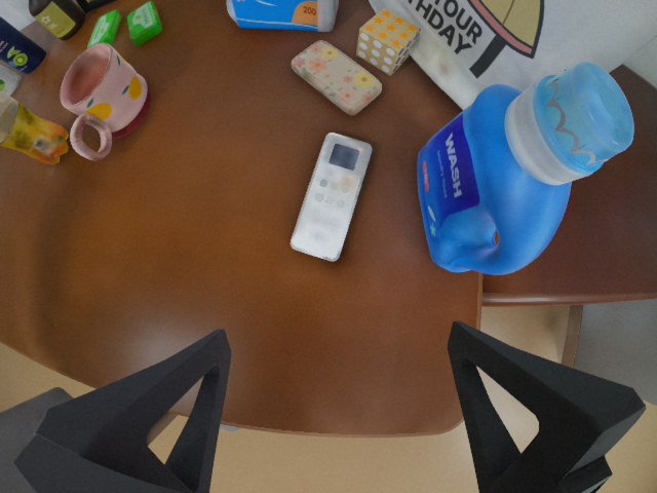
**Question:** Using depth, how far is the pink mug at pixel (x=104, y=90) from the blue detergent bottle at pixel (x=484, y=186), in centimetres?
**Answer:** Looks like 39.8 cm.

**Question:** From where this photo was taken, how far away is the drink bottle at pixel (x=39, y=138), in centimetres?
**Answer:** I'd say 26.6 cm.

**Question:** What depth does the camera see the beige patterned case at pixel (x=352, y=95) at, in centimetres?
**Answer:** 31.4 cm or so.

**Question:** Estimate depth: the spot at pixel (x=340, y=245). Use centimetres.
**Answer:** Around 31.2 cm.

